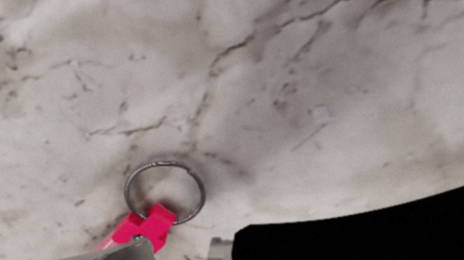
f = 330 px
**Question:** distance left right from fingers to the pink keyring?
1. right: 2.4 centimeters
2. left: 2.4 centimeters
**Answer:** 2.

**Question:** Distance the end effector must still advance to come level with the pink keyring?
1. 1.0 centimeters
2. 2.2 centimeters
**Answer:** 2.

**Question:** Quick sanity check: is pixel column 86, row 25 closer than 9.8 centimeters to the end effector tips?
1. No
2. Yes
**Answer:** 2.

